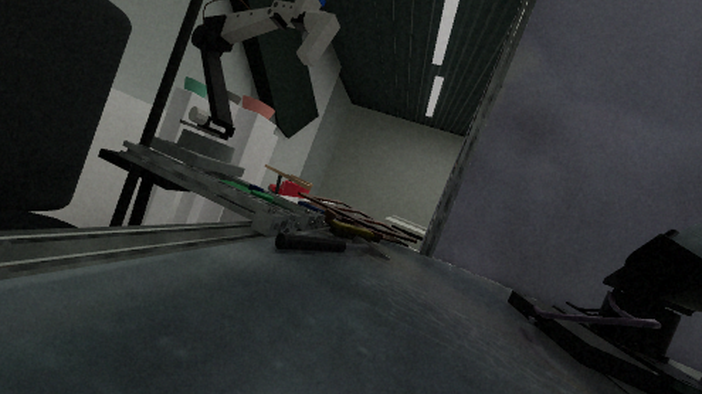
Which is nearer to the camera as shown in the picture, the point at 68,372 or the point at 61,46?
the point at 68,372

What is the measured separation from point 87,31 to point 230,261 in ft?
2.725

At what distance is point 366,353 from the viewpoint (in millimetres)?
142

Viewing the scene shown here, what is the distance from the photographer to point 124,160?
1.976 ft

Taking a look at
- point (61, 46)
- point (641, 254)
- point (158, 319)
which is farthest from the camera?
point (61, 46)

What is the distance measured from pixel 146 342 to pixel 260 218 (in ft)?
0.682

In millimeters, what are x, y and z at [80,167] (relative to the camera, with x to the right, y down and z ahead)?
(-804, -85, 668)

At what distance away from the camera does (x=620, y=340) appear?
29.9 centimetres

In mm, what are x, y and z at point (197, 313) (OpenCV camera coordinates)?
(-84, 64, 124)

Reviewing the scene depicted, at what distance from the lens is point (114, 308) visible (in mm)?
108

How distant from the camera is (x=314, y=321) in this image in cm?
15.6

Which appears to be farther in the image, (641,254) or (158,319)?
(641,254)

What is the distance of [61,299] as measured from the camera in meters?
0.102

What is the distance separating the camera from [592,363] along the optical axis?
0.823 feet

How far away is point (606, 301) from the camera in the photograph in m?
0.331

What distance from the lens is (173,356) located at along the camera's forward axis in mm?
95

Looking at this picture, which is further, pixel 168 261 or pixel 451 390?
pixel 168 261

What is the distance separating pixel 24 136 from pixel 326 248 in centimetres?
80.8

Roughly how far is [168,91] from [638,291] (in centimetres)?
96.0

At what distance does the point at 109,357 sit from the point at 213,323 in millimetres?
40

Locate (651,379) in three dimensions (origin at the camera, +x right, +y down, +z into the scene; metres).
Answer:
(0.306, 0.186, 0.240)

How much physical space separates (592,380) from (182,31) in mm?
943

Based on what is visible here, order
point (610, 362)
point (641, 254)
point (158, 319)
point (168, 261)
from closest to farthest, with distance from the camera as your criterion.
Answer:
point (158, 319) < point (168, 261) < point (610, 362) < point (641, 254)
